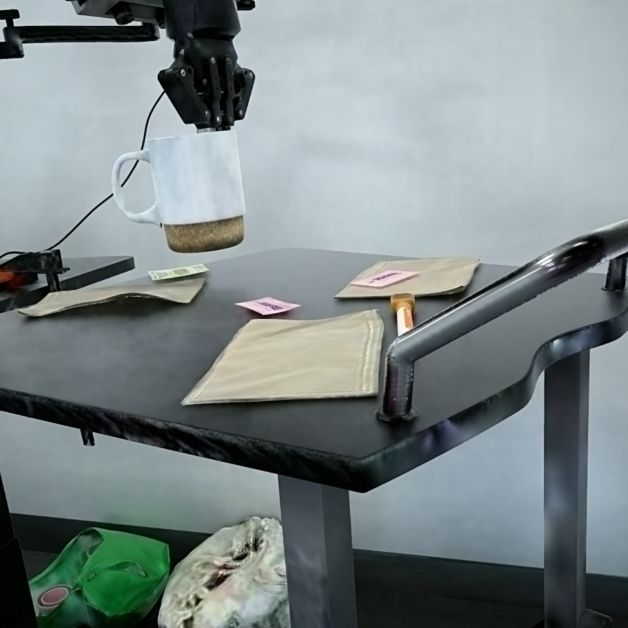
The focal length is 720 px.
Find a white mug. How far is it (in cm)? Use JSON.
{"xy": [208, 191], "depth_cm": 68.9}
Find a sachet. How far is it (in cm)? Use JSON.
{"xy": [152, 273], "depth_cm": 81.0}
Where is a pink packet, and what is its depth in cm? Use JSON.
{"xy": [264, 308], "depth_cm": 58.5}
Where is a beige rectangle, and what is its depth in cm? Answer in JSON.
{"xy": [247, 368], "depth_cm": 43.8}
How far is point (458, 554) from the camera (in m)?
1.69
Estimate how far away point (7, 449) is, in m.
2.05
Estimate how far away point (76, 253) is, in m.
1.79
